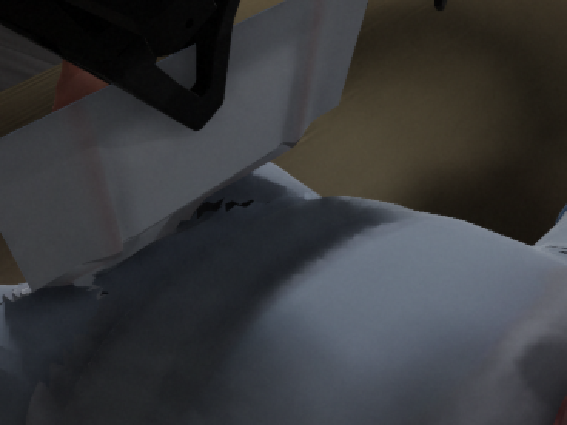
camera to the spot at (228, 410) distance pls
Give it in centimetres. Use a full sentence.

The image puts the spot at (228, 410) at a depth of 32.0 cm.

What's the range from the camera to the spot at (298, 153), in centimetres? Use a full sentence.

In camera coordinates, the spot at (298, 153) has a depth of 64.6 cm.

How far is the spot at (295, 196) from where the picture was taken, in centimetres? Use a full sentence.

The spot at (295, 196) sits 44.3 cm from the camera.

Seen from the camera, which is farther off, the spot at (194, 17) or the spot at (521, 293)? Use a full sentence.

Between the spot at (194, 17) and the spot at (521, 293), the greater distance from the camera belongs to the spot at (521, 293).

